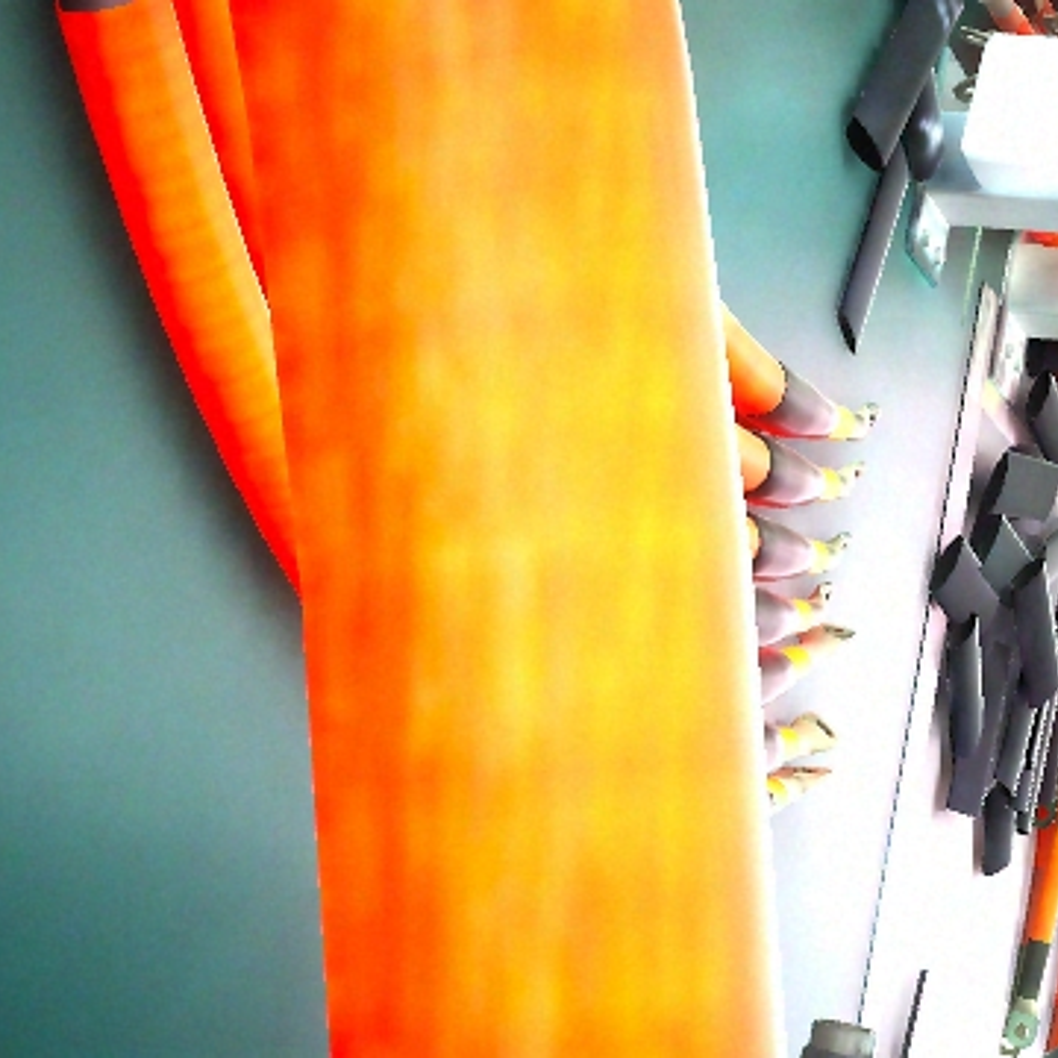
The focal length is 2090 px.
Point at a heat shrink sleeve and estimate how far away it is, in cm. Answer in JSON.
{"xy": [1047, 683], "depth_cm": 94.1}
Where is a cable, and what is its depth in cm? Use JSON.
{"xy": [780, 559], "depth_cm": 64.8}
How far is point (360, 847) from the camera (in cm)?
8.1
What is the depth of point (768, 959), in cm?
8.3
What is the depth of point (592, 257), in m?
0.080
